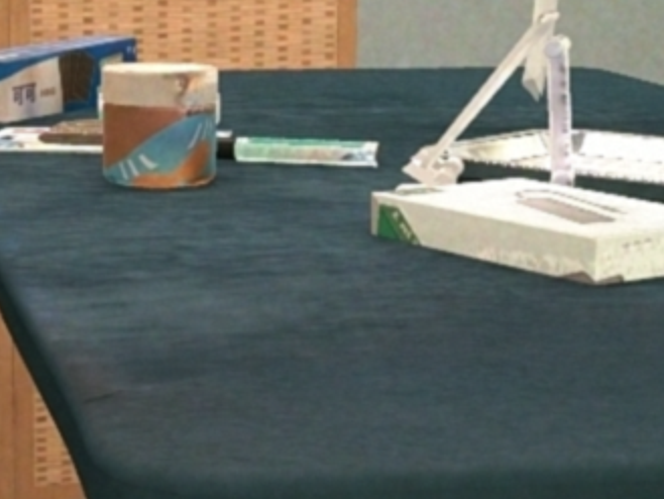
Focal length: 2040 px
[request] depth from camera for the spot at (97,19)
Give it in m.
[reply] 2.73
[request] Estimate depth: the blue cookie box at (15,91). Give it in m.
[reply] 1.60
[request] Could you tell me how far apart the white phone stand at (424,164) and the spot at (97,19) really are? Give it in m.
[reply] 1.59
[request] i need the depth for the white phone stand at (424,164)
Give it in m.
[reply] 1.21
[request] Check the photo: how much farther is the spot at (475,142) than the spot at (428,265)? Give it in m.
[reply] 0.36
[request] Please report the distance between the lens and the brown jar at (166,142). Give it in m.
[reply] 1.26
